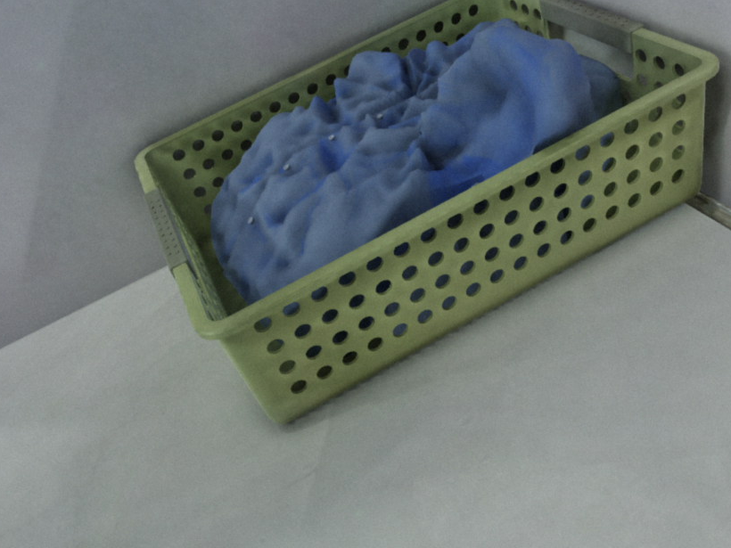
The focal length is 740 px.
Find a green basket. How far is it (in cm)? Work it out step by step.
Pixel: (619, 194)
Opposite edges: (183, 301), (694, 46)
Apparent span = √((694 - 183)² + (301 - 46)²) = 571 px
Physical span ≈ 28.7 cm
Depth = focal length × physical span / apparent span = 740 × 28.7 / 571 = 37.2 cm
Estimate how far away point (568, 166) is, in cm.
35.4
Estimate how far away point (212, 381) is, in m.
0.41
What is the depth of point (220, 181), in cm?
52.3
